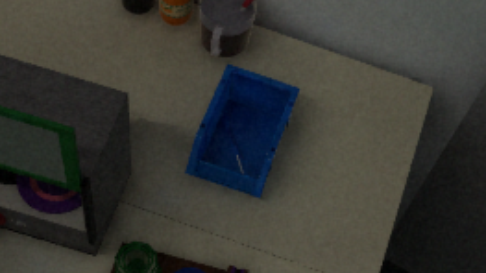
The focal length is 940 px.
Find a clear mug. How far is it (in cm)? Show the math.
Position in the image: (237, 24)
Edges: (200, 18), (255, 18)
Size in the image = 255 − 200 = 55 px
Real size ≈ 9.4 cm
Distance from the camera = focal length × real size ÷ size in the image = 940 × 9.4 ÷ 55 = 160.7 cm
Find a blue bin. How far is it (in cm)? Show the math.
Position in the image: (263, 118)
Edges: (222, 186), (260, 75)
Size in the image = √((260 − 222)² + (186 − 75)²) = 117 px
Real size ≈ 18.4 cm
Distance from the camera = focal length × real size ÷ size in the image = 940 × 18.4 ÷ 117 = 147.8 cm
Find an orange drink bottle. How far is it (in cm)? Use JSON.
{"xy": [178, 10], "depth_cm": 155.7}
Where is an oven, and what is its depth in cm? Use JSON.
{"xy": [8, 130], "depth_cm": 108.3}
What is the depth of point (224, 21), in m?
1.532
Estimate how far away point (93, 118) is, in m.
1.222
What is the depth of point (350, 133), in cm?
154.4
